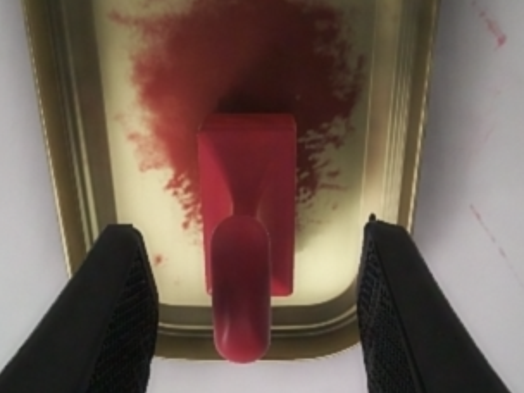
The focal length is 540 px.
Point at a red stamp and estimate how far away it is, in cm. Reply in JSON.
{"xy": [235, 219], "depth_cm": 8.6}
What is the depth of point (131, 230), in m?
0.087
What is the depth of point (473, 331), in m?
0.157
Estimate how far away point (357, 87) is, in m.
0.127
